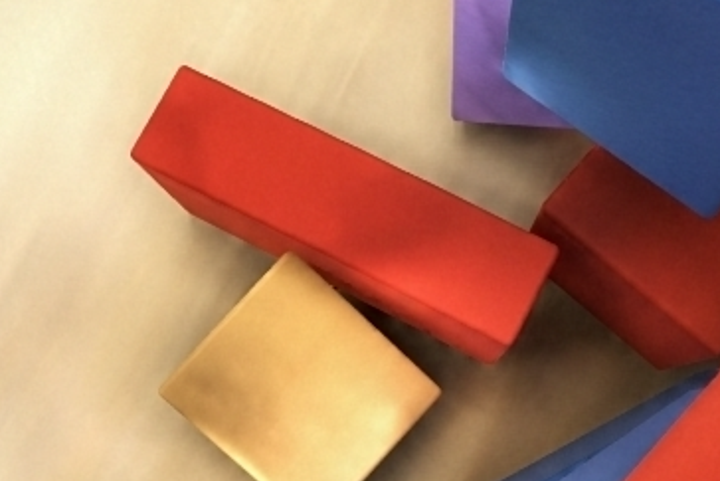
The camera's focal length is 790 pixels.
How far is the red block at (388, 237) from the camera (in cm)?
13.2
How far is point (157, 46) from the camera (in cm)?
17.2
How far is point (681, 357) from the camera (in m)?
0.139
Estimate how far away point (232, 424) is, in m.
0.143
